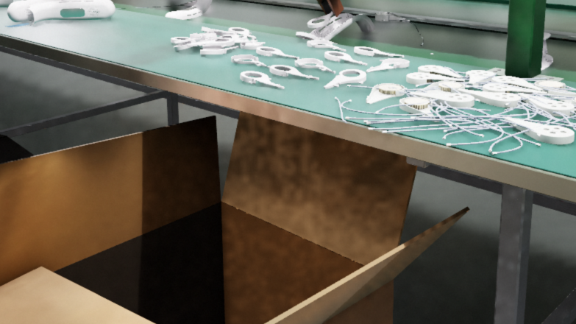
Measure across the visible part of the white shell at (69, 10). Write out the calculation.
Physical size ≈ 19.3 cm
Opposite edges: (33, 14), (113, 7)
Size in the image = √((113 - 33)² + (14 - 7)²) = 80 px
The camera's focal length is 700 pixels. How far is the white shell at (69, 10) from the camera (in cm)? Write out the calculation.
Depth = focal length × physical size / size in the image = 700 × 19.3 / 80 = 168.9 cm
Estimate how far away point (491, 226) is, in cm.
225.8
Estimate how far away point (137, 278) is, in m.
1.254
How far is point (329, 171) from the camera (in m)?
1.205
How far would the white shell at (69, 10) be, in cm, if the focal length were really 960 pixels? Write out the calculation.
Depth = focal length × physical size / size in the image = 960 × 19.3 / 80 = 231.6 cm
